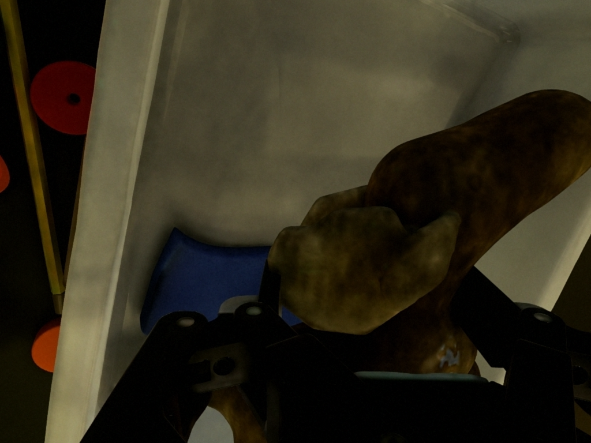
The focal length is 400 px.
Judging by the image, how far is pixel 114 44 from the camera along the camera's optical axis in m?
0.118

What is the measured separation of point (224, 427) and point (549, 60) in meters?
0.325

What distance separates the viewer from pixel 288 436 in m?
0.078

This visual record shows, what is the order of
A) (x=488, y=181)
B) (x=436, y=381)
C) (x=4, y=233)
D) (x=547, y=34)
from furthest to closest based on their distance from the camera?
1. (x=547, y=34)
2. (x=4, y=233)
3. (x=488, y=181)
4. (x=436, y=381)

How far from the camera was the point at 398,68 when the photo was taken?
0.855 ft

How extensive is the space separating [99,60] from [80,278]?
0.237ft

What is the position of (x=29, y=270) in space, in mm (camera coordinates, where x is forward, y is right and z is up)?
(225, -149, -28)

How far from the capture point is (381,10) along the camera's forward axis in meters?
0.243

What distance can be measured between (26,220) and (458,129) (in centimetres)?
21.7

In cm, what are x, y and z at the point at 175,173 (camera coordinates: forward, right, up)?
(23.1, -6.9, 2.7)

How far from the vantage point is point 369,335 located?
0.491 ft

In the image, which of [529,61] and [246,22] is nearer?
[246,22]

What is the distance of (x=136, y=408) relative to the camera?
0.265ft

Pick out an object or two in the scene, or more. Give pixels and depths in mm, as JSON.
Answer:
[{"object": "pencil", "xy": [18, 79], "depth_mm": 185}]

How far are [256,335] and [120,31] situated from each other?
9.6 cm

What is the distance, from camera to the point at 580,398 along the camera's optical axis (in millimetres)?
115

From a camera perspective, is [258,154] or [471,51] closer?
[258,154]

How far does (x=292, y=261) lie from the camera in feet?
0.461
